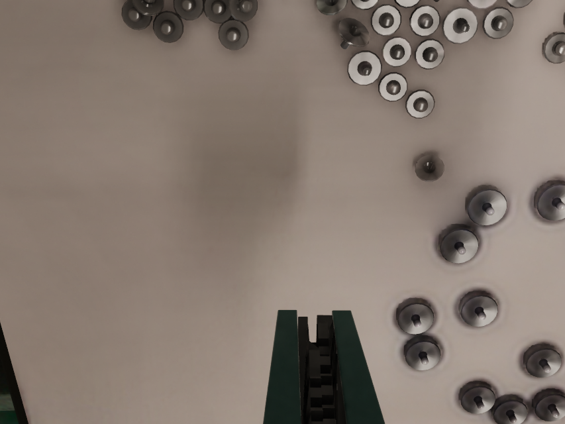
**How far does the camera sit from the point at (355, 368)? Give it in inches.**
Roughly 4.4 inches

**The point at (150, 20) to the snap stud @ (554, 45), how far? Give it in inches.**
Roughly 4.4 inches

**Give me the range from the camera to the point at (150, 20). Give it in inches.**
Roughly 6.7 inches

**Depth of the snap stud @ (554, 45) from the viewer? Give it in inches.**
Roughly 6.7 inches

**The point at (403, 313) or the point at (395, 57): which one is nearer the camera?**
The point at (395, 57)

